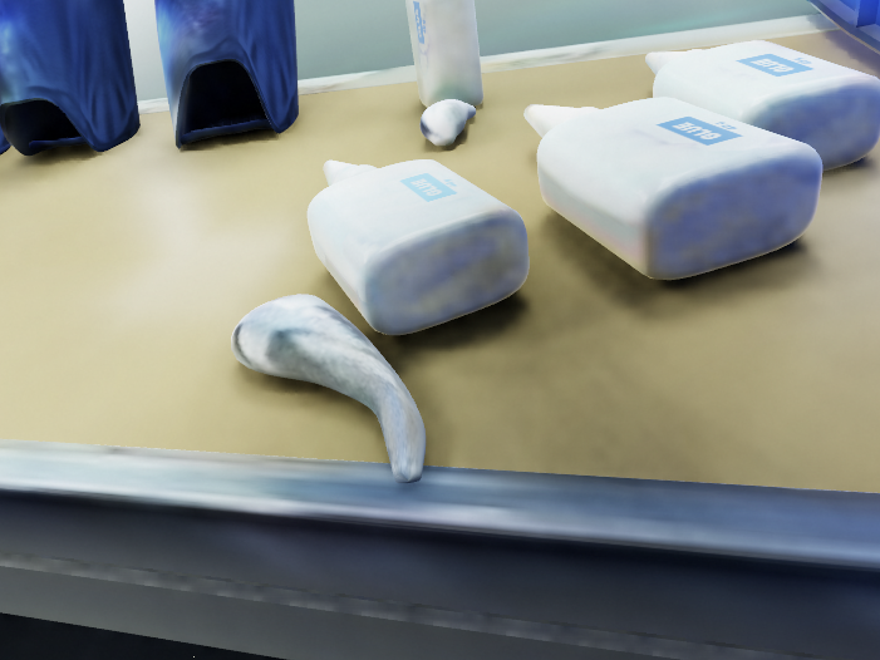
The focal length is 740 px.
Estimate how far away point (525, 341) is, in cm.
22.1
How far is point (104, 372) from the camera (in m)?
0.254
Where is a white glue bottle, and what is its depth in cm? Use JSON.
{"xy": [702, 175], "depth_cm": 21.3}
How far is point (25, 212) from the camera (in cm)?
42.2
